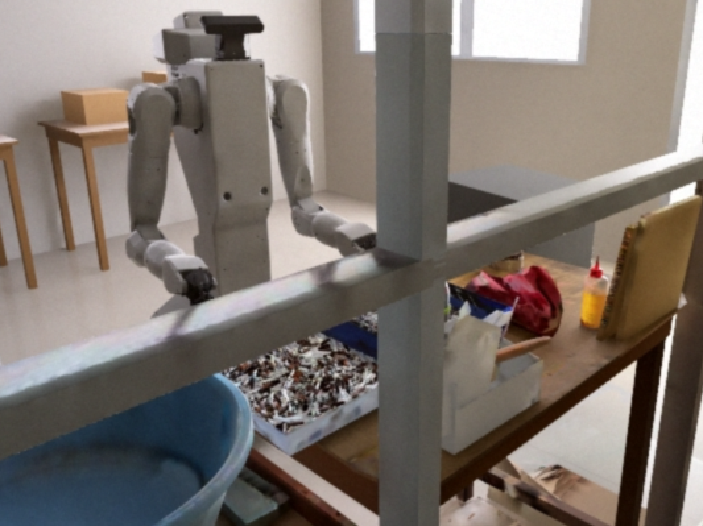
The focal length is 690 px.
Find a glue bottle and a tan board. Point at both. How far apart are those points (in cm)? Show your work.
Glue bottle: at (592, 280), depth ≈ 131.4 cm
Tan board: at (666, 240), depth ≈ 128.2 cm
Offset in the image plane ≈ 14.7 cm
Depth offset = 131.4 − 128.2 = 3.2 cm
Straight-line distance = √(offset in the image plane² + depth offset²) = √(14.7² + 3.2²) = 15.0 cm
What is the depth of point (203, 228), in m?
2.217
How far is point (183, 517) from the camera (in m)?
0.646
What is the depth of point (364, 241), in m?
2.098
